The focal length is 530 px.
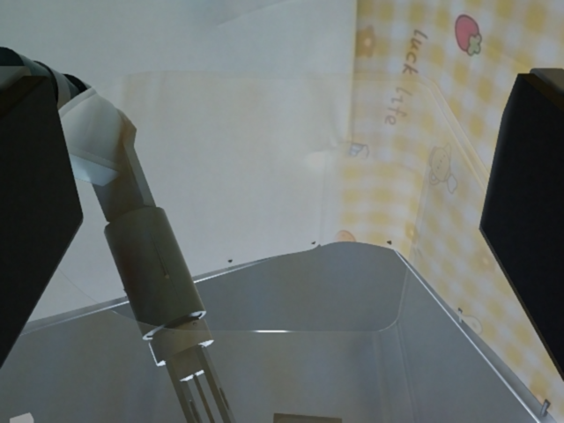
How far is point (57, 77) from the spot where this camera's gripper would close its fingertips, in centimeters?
35.6

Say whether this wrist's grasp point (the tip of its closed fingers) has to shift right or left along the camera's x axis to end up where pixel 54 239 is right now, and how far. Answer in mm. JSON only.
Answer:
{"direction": "left", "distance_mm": 30}

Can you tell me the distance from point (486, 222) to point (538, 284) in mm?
17

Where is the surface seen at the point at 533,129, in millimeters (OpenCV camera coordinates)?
(30, -10, 63)

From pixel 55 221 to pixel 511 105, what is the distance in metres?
0.062

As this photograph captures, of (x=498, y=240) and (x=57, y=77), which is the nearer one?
(x=498, y=240)

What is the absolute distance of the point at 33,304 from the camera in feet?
0.208

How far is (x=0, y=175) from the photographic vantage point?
0.183 feet

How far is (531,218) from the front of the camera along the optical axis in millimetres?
63

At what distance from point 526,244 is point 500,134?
0.018m

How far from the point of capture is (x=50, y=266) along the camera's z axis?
68mm

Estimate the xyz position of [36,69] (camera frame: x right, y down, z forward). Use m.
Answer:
(-0.169, -0.098, 0.363)

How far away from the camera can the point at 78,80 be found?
1.349ft

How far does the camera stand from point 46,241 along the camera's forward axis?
0.219 ft

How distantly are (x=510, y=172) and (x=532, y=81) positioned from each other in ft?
0.038

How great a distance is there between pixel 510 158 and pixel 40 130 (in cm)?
6.0

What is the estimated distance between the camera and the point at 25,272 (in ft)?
0.202

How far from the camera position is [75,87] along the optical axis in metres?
0.405

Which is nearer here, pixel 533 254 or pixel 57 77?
pixel 533 254

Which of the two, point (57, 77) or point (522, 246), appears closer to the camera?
point (522, 246)

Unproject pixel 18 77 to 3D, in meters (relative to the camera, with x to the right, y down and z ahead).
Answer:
(-0.033, -0.017, 0.066)

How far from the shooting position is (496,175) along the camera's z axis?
0.073m

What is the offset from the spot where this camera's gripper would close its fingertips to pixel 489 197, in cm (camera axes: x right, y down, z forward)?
(3.0, 0.6, 0.1)

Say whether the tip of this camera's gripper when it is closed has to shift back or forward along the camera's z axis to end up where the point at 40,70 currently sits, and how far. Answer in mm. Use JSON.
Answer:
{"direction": "forward", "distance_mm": 292}

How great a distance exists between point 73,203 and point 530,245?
6.1 centimetres
